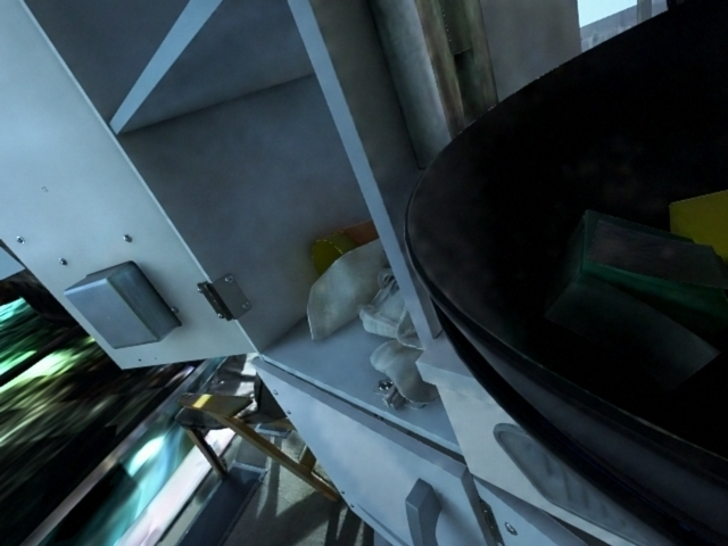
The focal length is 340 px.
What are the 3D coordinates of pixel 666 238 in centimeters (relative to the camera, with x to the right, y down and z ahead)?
(7.9, -0.9, 8.9)

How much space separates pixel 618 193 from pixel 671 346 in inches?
3.03

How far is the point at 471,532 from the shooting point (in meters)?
0.222

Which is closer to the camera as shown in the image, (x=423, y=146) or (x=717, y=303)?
(x=717, y=303)

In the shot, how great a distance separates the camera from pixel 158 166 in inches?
11.31

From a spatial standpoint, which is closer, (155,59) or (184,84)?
(155,59)

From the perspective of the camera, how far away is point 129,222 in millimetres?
322

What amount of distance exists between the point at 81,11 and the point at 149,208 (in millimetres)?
145

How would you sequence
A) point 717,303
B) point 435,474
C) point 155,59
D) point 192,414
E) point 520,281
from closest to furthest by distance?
1. point 717,303
2. point 520,281
3. point 155,59
4. point 435,474
5. point 192,414

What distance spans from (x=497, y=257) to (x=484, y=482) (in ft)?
0.458

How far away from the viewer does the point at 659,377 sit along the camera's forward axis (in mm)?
77

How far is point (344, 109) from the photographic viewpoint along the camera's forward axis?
111 millimetres

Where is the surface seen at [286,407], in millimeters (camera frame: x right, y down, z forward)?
(-87, 150, 380)

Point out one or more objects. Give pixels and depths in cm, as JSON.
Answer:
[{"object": "green block", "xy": [676, 312], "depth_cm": 7.4}]

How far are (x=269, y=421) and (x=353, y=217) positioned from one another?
45.18 inches

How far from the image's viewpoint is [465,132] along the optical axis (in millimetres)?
115

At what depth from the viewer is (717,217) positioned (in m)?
0.089

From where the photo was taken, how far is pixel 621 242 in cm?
8.6
